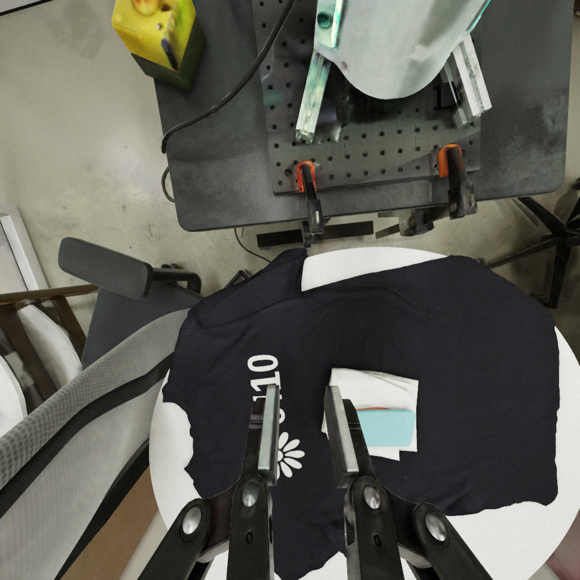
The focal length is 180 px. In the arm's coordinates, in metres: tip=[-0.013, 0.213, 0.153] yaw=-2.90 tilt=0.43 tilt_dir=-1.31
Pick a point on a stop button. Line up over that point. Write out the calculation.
Stop button: at (168, 28)
Spot straight below the gripper: (295, 308)
Gap right in the picture: about -0.152 m
Gap up in the picture: about 0.356 m
Picture right, in the arm's axes = (cos(yaw), sin(yaw)) = (cos(-2.90), sin(-2.90)) = (-0.971, -0.239)
Picture up, in the arm's axes = (-sin(yaw), cos(yaw)) = (0.239, -0.971)
Move = gap right * picture right + gap up * picture up = -0.152 * (-0.971, -0.239) + 0.356 * (0.239, -0.971) = (0.233, -0.309) m
Target = tip + move = (-0.013, 0.213) + (0.233, -0.309) = (0.220, -0.096) m
Length of the move = sqrt(0.233^2 + (-0.309)^2) = 0.387 m
Lined up to begin with (within 0.02 m)? 0.387 >= 0.02, so no
